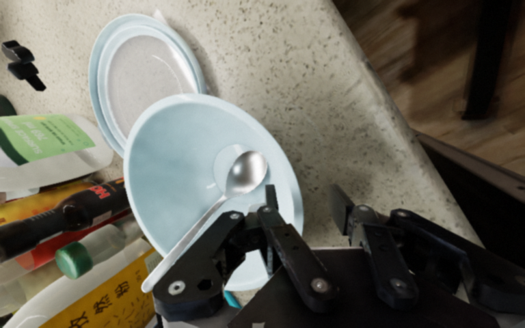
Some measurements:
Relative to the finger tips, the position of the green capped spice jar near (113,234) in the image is lower.
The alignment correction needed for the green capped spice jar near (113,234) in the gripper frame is 8.9 inches left and 3.9 inches down.
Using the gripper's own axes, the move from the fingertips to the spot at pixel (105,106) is 9.9 inches left, 2.4 inches up and 6.5 inches forward.
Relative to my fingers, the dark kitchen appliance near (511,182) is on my right.
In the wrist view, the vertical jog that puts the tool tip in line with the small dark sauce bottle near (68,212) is 2.0 inches down.
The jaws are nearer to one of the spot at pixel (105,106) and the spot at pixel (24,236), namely the spot at pixel (24,236).
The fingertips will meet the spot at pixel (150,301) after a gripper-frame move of 7.6 inches left, 8.4 inches down and 3.3 inches forward.
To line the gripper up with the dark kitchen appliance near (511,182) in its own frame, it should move 12.0 inches right and 1.4 inches down.
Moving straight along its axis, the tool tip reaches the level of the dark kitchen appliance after 4.1 inches.
